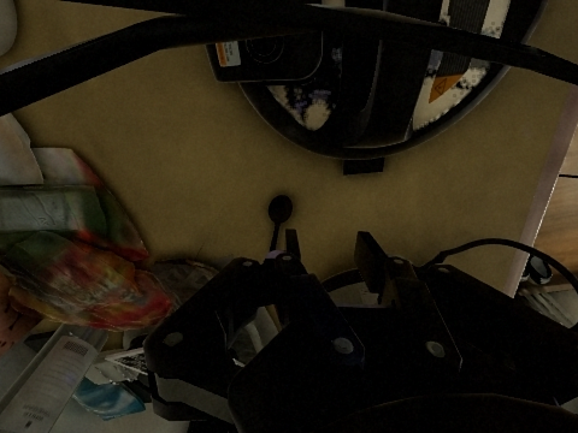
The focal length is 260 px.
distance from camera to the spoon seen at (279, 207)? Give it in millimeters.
332 millimeters
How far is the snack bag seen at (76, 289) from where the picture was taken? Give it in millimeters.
337 millimeters
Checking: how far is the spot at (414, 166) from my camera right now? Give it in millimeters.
303 millimeters
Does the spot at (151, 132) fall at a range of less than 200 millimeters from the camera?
nope
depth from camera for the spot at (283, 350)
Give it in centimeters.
7.5 centimeters
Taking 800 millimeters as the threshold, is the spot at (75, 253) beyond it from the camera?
nope
